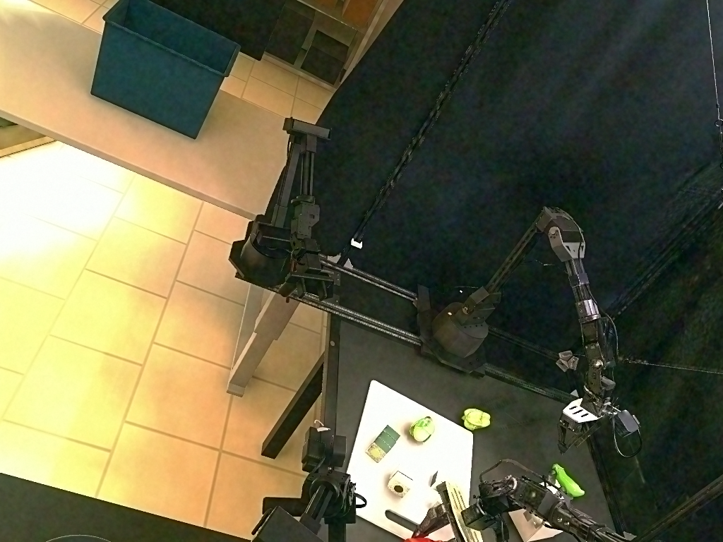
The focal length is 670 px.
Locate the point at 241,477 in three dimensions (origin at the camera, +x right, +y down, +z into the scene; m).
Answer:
(-0.376, 0.646, 2.096)

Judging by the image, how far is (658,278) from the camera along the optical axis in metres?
1.782

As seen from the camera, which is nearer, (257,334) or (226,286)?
(257,334)

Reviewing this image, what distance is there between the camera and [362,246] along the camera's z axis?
1.769 m

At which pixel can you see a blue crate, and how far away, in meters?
(188, 65), 1.849 meters

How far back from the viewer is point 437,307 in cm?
182.4

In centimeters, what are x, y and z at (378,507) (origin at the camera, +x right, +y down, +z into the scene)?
(3.3, 45.3, 128.3)

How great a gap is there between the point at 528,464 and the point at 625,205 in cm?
68.2

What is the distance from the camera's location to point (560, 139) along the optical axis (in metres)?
1.592

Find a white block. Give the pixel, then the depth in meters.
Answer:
(404, 487), 1.309 meters

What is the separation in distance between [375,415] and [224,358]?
109.5 cm

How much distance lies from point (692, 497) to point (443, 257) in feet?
2.671

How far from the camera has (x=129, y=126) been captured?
1896 millimetres

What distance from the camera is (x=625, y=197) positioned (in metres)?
1.664

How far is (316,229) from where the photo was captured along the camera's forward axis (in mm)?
1760

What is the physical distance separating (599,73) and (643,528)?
1031 mm

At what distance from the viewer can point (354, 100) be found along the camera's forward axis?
62.82 inches

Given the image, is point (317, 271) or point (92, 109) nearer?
point (317, 271)

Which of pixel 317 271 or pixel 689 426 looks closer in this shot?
pixel 317 271
